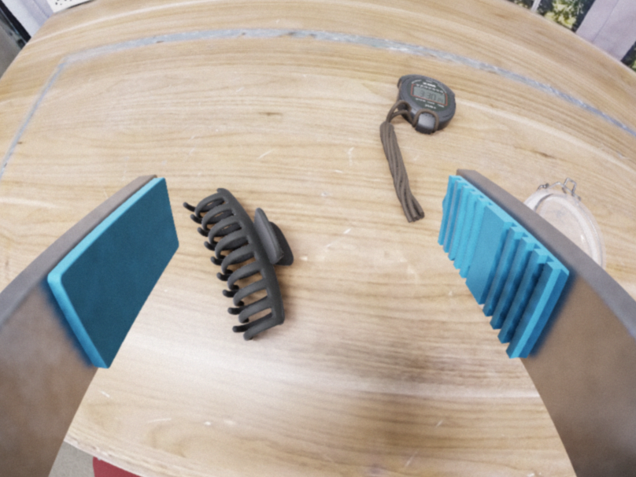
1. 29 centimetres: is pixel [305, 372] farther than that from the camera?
No.
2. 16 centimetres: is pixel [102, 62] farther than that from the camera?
Yes.
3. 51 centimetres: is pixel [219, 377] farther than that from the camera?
No.
